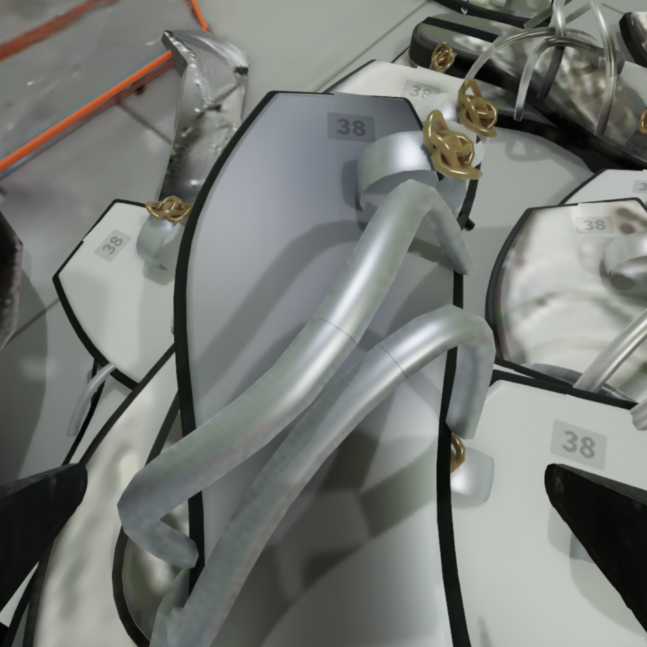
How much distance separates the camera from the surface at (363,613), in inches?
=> approximately 3.6 inches
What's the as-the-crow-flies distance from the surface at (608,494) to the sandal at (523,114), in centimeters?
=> approximately 35.5 centimeters
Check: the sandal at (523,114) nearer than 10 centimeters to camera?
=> no
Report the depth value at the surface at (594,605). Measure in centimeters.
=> approximately 13.2 centimeters
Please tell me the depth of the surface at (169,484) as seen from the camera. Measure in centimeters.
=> approximately 6.9 centimeters
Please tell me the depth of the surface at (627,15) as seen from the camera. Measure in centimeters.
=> approximately 39.8 centimeters
